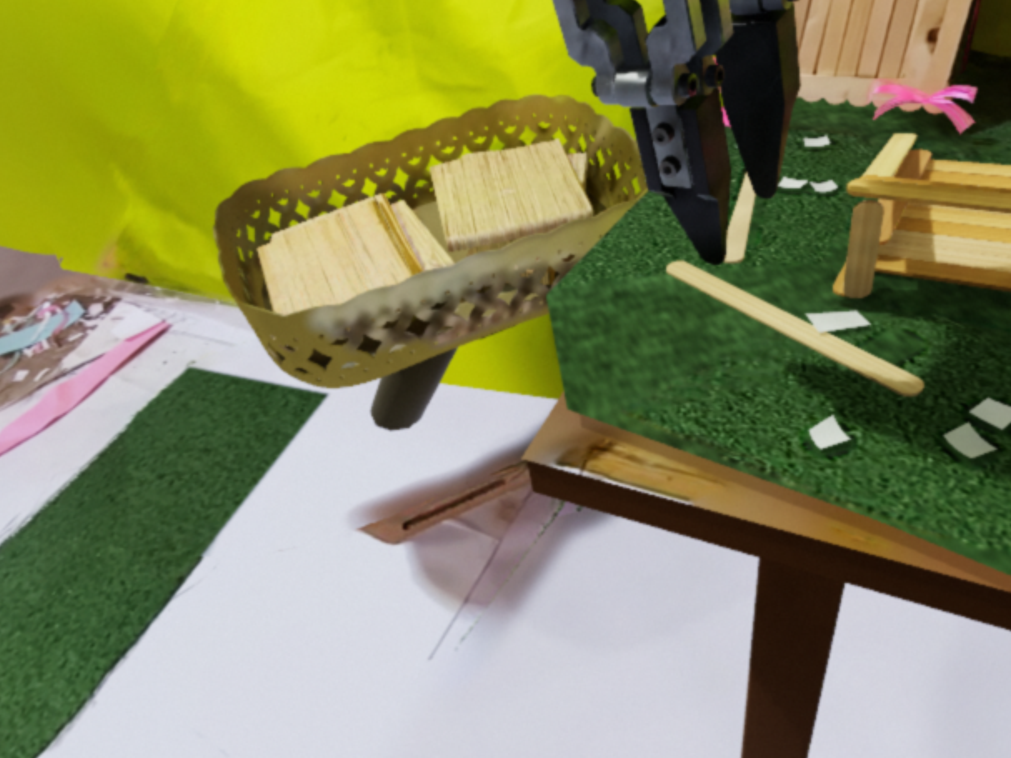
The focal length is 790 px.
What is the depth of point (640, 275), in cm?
32.1
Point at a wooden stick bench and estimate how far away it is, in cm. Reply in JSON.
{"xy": [911, 219], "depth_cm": 31.5}
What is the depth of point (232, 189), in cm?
86.2
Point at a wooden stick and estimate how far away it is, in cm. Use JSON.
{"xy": [890, 374], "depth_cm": 25.6}
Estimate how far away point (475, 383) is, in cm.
77.2
